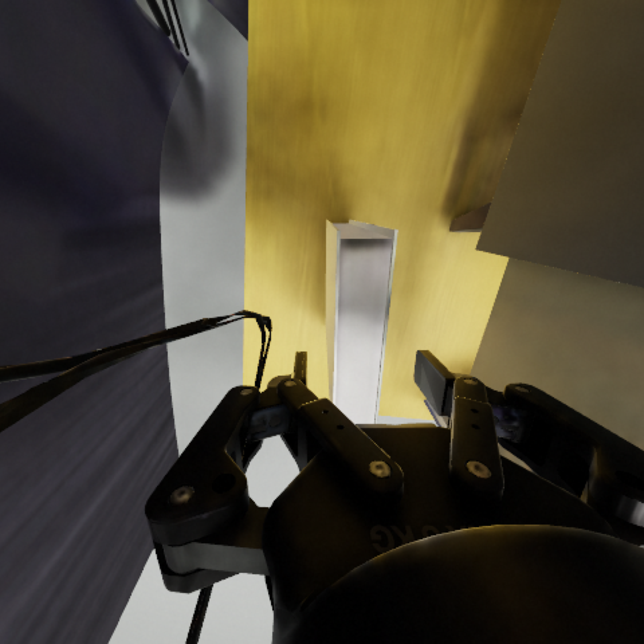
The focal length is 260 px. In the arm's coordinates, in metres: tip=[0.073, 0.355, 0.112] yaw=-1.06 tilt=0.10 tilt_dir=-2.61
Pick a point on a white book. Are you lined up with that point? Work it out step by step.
White book: at (353, 248)
Spot straight below the gripper: (356, 351)
Error right in the image ≈ -0.005 m
Error up in the image ≈ 0.068 m
Image right, in the arm's axes = (cos(yaw), sin(yaw)) = (cos(-1.06), sin(-1.06)) = (0.489, -0.872)
Image up, in the arm's axes = (-sin(yaw), cos(yaw)) = (0.872, 0.489)
Move = error right · image right + error up · image up = -0.005 · (0.489, -0.872) + 0.068 · (0.872, 0.489) = (0.057, 0.038) m
Goal = tip + move = (0.073, 0.355) + (0.057, 0.038) = (0.130, 0.393) m
Distance to move = √(0.057² + 0.038²) = 0.069 m
Lined up (within 0.02 m)? 0.069 ≥ 0.02, so no
